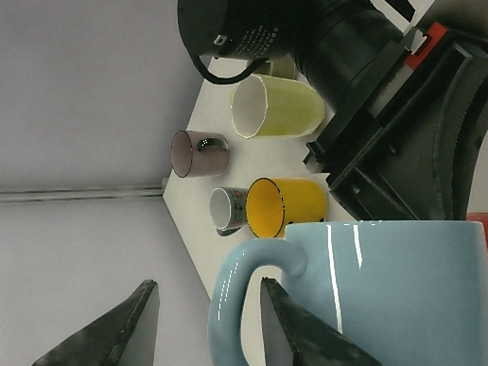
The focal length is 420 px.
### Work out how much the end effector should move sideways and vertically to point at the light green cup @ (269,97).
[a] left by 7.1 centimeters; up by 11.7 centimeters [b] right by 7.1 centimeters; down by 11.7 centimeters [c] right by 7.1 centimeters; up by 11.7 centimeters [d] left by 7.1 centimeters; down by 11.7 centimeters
[c]

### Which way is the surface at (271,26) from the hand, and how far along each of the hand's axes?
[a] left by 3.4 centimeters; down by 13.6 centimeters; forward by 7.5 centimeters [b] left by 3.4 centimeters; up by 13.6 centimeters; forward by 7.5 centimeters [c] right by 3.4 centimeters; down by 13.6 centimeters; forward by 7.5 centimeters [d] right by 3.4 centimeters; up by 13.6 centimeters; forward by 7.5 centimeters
[d]

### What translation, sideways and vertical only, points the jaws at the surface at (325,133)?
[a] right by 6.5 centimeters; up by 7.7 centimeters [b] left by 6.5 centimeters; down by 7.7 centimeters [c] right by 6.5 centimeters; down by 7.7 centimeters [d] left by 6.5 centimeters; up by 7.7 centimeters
[a]

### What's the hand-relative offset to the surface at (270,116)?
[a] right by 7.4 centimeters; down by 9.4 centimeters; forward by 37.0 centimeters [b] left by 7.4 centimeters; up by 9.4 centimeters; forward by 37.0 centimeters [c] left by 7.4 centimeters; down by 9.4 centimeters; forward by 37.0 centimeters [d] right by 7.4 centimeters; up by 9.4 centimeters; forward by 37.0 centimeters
[d]

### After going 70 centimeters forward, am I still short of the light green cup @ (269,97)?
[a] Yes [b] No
[b]

